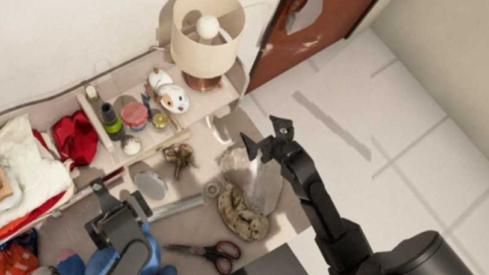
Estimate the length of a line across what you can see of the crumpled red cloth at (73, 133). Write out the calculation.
Physical size ~ 14.0 cm
Endpoints: (66, 115), (87, 165)
Apparent size = sqrt((87 - 66)**2 + (165 - 115)**2) = 54 px
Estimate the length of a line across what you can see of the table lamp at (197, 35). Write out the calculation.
Physical size ~ 16.3 cm
Endpoints: (171, 28), (238, 48)
Apparent size = sqrt((238 - 171)**2 + (48 - 28)**2) = 70 px
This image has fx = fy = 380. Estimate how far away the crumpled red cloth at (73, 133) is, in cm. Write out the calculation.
Depth = focal length * physical size / apparent size = 380 * 14.0 / 54 = 98.5 cm
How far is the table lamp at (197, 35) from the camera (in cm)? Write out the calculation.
Depth = focal length * physical size / apparent size = 380 * 16.3 / 70 = 88.5 cm
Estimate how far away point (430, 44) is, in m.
2.148
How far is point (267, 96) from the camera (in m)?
2.133
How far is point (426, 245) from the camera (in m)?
0.619
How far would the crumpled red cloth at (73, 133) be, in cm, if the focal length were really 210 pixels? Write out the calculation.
Depth = focal length * physical size / apparent size = 210 * 14.0 / 54 = 54.4 cm
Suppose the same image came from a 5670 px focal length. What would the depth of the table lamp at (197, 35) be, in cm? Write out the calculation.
Depth = focal length * physical size / apparent size = 5670 * 16.3 / 70 = 1320.3 cm
